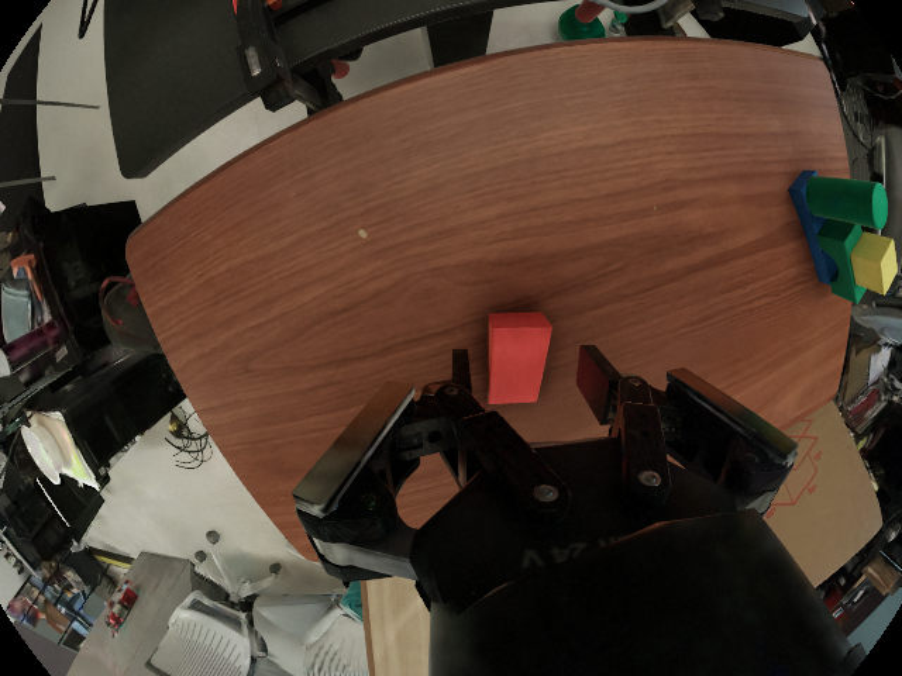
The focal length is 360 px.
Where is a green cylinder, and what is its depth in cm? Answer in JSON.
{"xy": [826, 202], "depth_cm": 13.2}
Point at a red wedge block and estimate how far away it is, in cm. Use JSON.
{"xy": [513, 331], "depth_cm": 17.9}
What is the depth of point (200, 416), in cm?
23.6
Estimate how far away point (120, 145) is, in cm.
16.5
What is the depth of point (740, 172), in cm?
16.4
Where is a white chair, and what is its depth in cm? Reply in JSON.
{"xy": [229, 645], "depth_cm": 98.1}
